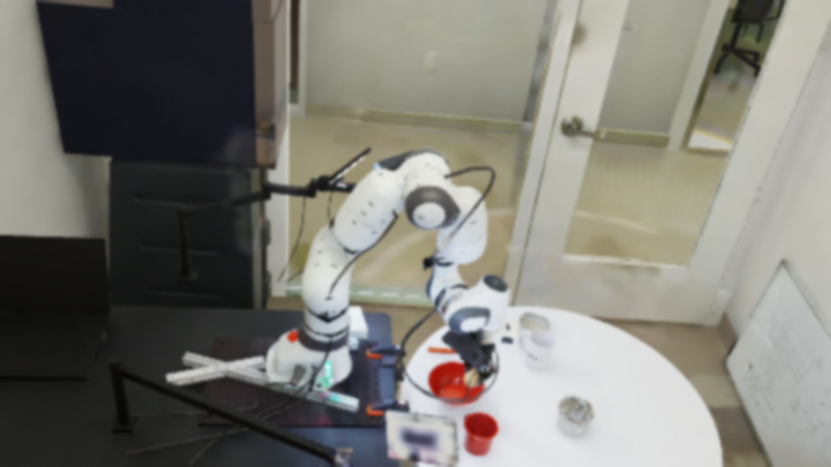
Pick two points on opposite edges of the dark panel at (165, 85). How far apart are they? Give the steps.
Physical size: about 76.7 cm
Edge pixels: (51, 85), (287, 85)
Apparent size = 287 - 51 = 236 px
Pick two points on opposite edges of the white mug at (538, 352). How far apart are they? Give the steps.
Physical size: about 12.2 cm
Edge pixels: (538, 330), (538, 371)
Apparent size = 371 - 330 = 41 px
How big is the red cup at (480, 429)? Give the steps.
Physical size: about 11.3 cm
Edge pixels: (478, 456), (482, 413)
Apparent size = sqrt((482 - 478)^2 + (456 - 413)^2) = 43 px
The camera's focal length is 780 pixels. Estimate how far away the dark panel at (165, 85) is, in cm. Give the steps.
Distance from the camera = focal length * physical size / apparent size = 780 * 76.7 / 236 = 253.5 cm
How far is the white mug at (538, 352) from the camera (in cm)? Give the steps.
Distance from the camera = focal length * physical size / apparent size = 780 * 12.2 / 41 = 232.1 cm
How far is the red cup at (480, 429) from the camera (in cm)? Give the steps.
Distance from the camera = focal length * physical size / apparent size = 780 * 11.3 / 43 = 205.0 cm
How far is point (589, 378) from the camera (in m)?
2.366
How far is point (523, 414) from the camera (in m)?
2.224
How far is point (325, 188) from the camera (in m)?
2.347
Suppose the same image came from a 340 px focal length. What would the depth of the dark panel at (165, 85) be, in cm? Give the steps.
Distance from the camera = focal length * physical size / apparent size = 340 * 76.7 / 236 = 110.5 cm
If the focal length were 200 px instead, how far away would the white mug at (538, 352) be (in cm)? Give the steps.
Distance from the camera = focal length * physical size / apparent size = 200 * 12.2 / 41 = 59.5 cm
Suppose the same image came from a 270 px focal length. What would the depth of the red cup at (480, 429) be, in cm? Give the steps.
Distance from the camera = focal length * physical size / apparent size = 270 * 11.3 / 43 = 71.0 cm
